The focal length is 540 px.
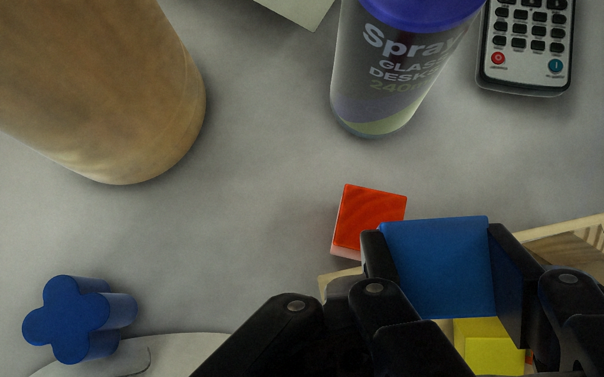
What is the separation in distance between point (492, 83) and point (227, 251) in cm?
17.3

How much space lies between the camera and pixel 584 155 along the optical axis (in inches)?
11.97

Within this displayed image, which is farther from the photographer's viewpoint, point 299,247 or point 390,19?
point 299,247

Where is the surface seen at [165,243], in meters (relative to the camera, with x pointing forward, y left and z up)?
(0.303, 0.077, -0.031)

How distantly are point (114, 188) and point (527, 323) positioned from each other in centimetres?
24.3

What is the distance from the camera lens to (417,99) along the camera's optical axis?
0.841 ft

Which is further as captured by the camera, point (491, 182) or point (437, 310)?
point (491, 182)

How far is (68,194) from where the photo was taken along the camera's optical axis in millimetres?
310

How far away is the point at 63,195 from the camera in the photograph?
0.31m

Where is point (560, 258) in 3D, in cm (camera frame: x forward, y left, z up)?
(27.4, -13.2, -3.6)

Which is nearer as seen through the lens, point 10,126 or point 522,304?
point 522,304

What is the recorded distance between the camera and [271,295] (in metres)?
0.29

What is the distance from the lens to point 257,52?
0.32 metres

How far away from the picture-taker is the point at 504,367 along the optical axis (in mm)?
262

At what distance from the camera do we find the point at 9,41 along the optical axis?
0.497ft

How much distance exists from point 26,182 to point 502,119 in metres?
0.28

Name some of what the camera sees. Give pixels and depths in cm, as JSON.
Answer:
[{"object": "blue block", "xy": [90, 325], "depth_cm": 25.5}]

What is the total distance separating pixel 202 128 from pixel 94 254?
0.09 m
